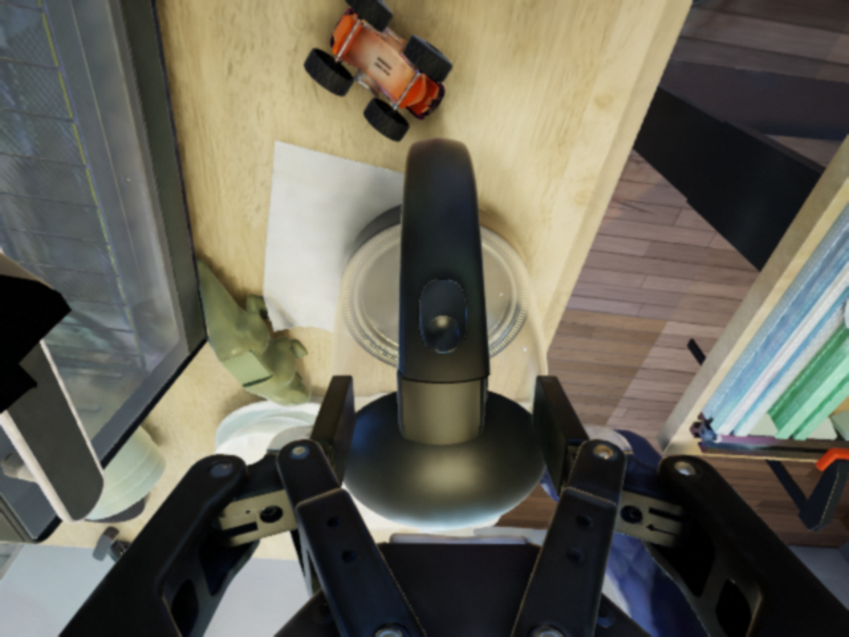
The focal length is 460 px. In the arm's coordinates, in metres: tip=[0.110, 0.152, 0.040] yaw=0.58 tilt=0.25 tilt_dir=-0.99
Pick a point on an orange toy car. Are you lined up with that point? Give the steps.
Orange toy car: at (394, 74)
Going straight down, the gripper lands at: (441, 348)
Gap right in the picture ≈ -0.024 m
Gap up in the picture ≈ 0.071 m
Picture right, in the arm's axes = (cos(yaw), sin(yaw)) = (cos(0.58), sin(0.58)) = (0.836, 0.548)
Picture up, in the arm's axes = (-sin(yaw), cos(yaw)) = (-0.548, 0.836)
Move = gap right × picture right + gap up × picture up = -0.024 × (0.836, 0.548) + 0.071 × (-0.548, 0.836) = (-0.059, 0.046) m
Target = tip + move = (0.110, 0.152) + (-0.059, 0.046) = (0.051, 0.198) m
Distance to move = √((-0.059)² + 0.046²) = 0.075 m
Lined up (within 0.02 m)? 0.075 ≥ 0.02, so no
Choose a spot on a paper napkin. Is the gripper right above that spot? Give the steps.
Paper napkin: at (316, 183)
Going straight down, the gripper lands at: (441, 348)
Gap right in the picture ≈ -0.086 m
Gap up in the picture ≈ -0.003 m
Picture right, in the arm's axes = (cos(yaw), sin(yaw)) = (cos(0.58), sin(0.58)) = (0.836, 0.548)
Picture up, in the arm's axes = (-sin(yaw), cos(yaw)) = (-0.548, 0.836)
Move = gap right × picture right + gap up × picture up = -0.086 × (0.836, 0.548) + (-0.003) × (-0.548, 0.836) = (-0.070, -0.050) m
Target = tip + move = (0.110, 0.152) + (-0.070, -0.050) = (0.040, 0.102) m
Distance to move = √((-0.070)² + (-0.050)²) = 0.086 m
Lined up (within 0.02 m)? 0.086 ≥ 0.02, so no
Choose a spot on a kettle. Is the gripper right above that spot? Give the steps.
Kettle: at (431, 443)
Going straight down, the gripper lands at: (441, 348)
Gap right in the picture ≈ -0.004 m
Gap up in the picture ≈ -0.051 m
Picture right, in the arm's axes = (cos(yaw), sin(yaw)) = (cos(0.58), sin(0.58)) = (0.836, 0.548)
Picture up, in the arm's axes = (-sin(yaw), cos(yaw)) = (-0.548, 0.836)
Move = gap right × picture right + gap up × picture up = -0.004 × (0.836, 0.548) + (-0.051) × (-0.548, 0.836) = (0.025, -0.045) m
Target = tip + move = (0.110, 0.152) + (0.025, -0.045) = (0.135, 0.107) m
Distance to move = √(0.025² + (-0.045)²) = 0.051 m
Lined up (within 0.02 m)? 0.051 ≥ 0.02, so no
